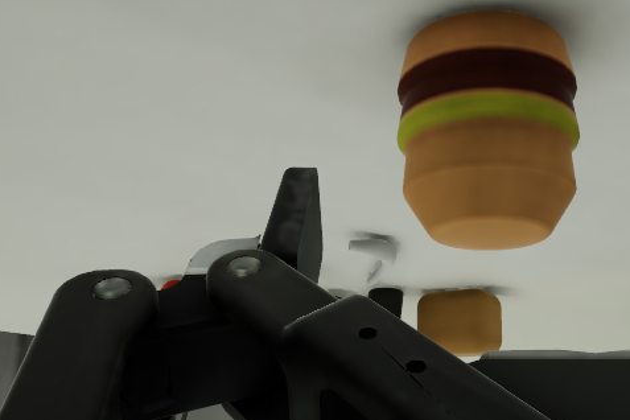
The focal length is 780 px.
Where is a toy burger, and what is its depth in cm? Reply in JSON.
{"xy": [493, 112], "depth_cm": 20.6}
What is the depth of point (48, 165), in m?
0.344
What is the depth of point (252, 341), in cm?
11.9
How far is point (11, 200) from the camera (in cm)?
39.2
